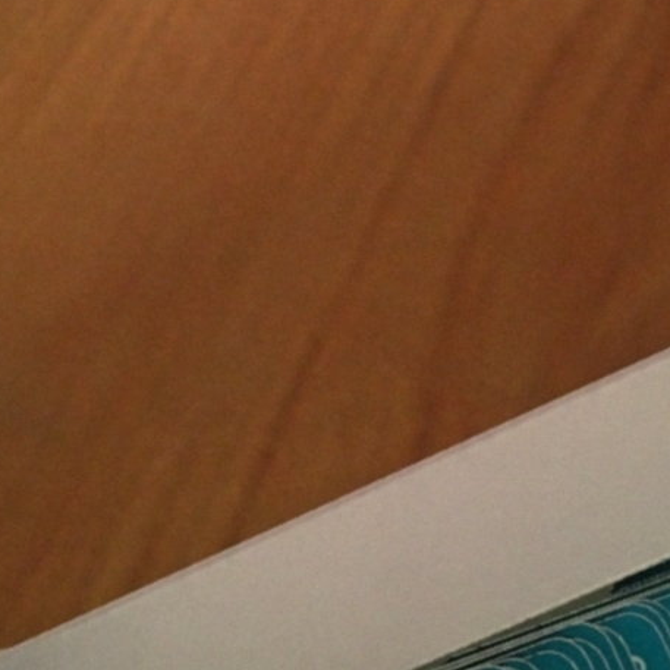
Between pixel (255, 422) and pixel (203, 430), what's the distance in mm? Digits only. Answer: 7
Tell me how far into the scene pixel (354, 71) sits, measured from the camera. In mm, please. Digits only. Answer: 148
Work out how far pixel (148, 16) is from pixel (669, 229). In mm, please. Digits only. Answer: 79
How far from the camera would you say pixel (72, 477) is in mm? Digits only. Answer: 149
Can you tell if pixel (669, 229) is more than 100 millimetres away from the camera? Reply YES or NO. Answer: YES
